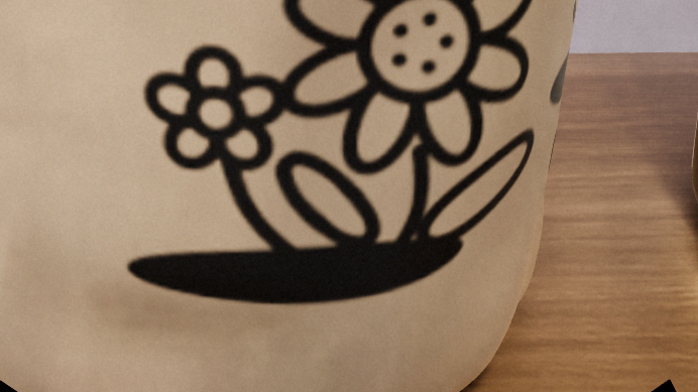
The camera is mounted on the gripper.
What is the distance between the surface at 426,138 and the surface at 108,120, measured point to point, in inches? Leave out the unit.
1.7
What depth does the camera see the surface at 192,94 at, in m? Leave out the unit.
0.147
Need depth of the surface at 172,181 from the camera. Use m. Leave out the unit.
0.153
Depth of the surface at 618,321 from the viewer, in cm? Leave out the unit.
21.5
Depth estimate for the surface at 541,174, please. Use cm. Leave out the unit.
18.4
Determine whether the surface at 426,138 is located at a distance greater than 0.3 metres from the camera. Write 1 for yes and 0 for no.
0
